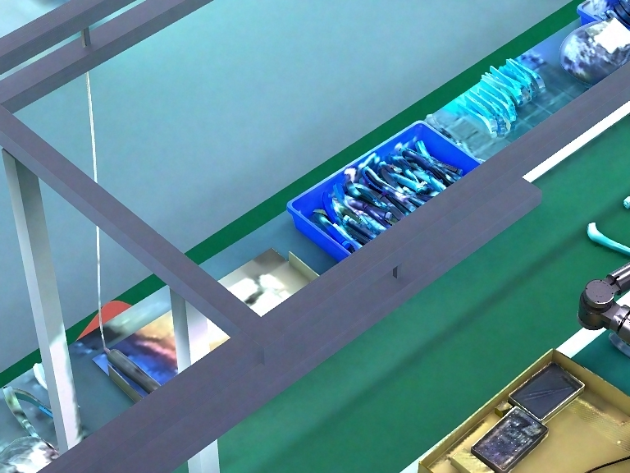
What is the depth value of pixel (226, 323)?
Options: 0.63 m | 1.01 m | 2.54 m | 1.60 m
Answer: 2.54 m
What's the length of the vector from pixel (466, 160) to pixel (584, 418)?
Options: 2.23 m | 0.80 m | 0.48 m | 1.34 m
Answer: 0.80 m
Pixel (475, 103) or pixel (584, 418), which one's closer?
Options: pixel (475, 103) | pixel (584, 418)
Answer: pixel (584, 418)
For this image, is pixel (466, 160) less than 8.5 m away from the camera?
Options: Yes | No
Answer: Yes
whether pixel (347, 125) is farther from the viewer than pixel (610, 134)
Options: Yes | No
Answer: Yes
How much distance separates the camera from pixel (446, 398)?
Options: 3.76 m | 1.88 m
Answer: 3.76 m
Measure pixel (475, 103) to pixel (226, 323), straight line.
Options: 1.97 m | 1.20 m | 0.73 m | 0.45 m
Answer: 1.97 m
